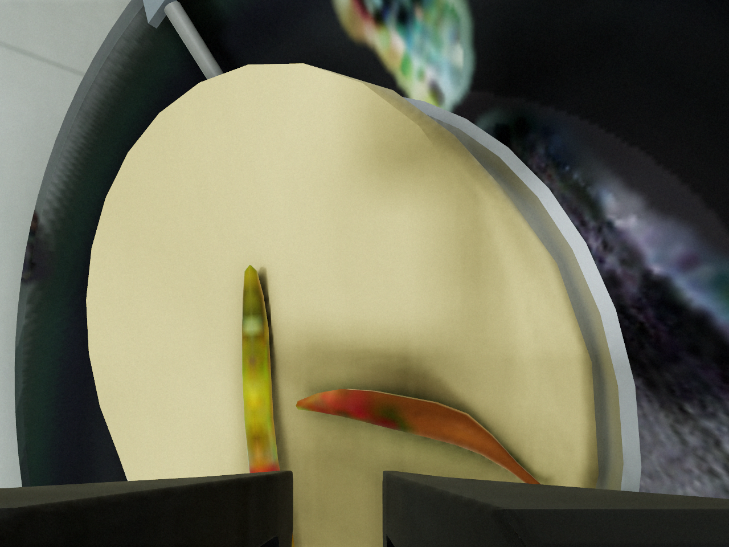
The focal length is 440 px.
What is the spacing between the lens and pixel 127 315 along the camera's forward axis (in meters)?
0.147

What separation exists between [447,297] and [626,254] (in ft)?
0.245

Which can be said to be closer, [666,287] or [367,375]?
[367,375]

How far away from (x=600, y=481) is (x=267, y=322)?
0.285 ft

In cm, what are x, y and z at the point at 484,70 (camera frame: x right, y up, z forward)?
(3.9, 6.7, 14.4)

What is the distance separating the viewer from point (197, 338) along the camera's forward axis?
0.131 meters

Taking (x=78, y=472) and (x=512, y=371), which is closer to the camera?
(x=512, y=371)

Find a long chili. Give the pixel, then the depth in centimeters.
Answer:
(257, 406), 10.8 centimeters

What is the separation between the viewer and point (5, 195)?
0.261 m

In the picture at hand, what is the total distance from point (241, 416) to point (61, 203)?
0.150 metres

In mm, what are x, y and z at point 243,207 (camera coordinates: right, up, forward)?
(-34, 18, 122)

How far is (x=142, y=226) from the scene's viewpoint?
0.143 metres

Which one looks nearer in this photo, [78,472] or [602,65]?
[602,65]

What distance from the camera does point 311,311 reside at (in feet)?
0.367

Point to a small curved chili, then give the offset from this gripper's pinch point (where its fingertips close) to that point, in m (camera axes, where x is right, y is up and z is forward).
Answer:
[368, 405], offset (0.006, 0.019, 0.005)

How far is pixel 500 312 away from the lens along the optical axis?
0.090 m

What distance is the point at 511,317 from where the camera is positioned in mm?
90

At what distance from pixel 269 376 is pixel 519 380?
6.1 cm

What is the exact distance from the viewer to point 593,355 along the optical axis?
0.099 meters
